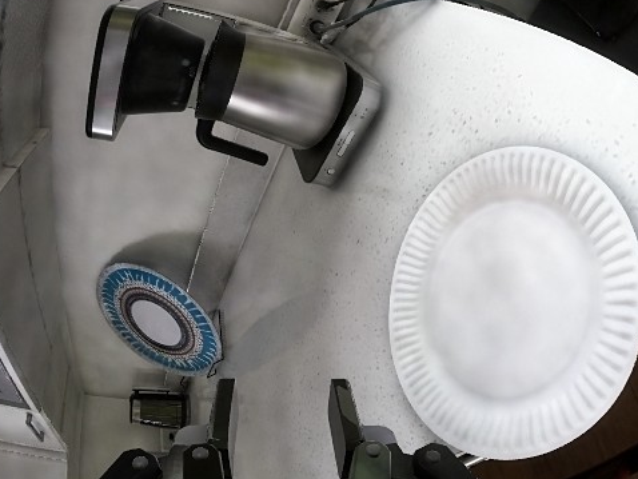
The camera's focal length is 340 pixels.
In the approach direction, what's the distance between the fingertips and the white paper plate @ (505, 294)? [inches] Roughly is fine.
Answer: 3 inches
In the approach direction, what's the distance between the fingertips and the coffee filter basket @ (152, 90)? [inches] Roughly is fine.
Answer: 11 inches
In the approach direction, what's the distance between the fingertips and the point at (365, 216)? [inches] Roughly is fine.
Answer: 11 inches
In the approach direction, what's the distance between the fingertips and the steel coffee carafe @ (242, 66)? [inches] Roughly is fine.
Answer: 12 inches
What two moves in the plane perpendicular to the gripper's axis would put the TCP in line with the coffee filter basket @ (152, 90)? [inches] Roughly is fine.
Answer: Left 6 inches, up 7 inches
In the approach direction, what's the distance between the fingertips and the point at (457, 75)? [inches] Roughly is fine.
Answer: 8 inches
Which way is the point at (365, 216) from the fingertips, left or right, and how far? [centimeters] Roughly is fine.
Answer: Right 10 centimeters
